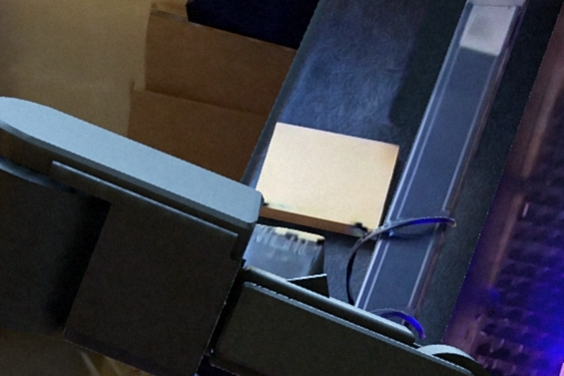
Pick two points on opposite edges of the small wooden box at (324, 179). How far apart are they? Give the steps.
Real span ≈ 9.5 cm
Endpoints: (262, 166), (389, 193)
Span in pixels = √((389 - 262)² + (193 - 166)²) = 130 px
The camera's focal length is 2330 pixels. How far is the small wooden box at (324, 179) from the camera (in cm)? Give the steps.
Distance = focal length · real span / span in pixels = 2330 · 9.5 / 130 = 170.3 cm
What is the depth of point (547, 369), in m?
1.58
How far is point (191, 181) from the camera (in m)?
1.29
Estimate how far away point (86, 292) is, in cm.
127.4
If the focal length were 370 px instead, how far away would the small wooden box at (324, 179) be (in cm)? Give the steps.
Distance = focal length · real span / span in pixels = 370 · 9.5 / 130 = 27.0 cm
